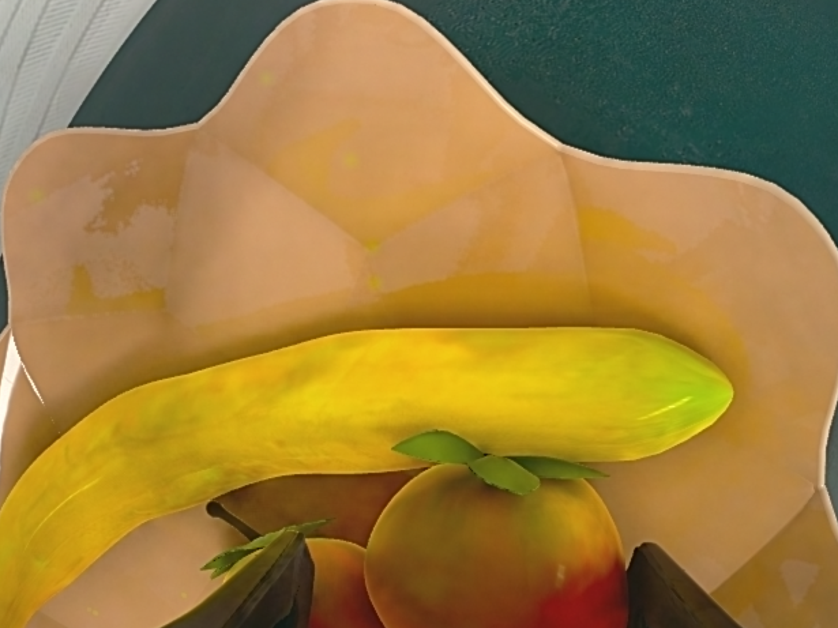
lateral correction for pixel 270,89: left
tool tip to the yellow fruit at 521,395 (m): 0.038
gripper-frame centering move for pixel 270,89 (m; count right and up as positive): [-0.044, 0.088]
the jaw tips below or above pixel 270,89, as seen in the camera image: below
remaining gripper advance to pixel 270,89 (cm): 4.6
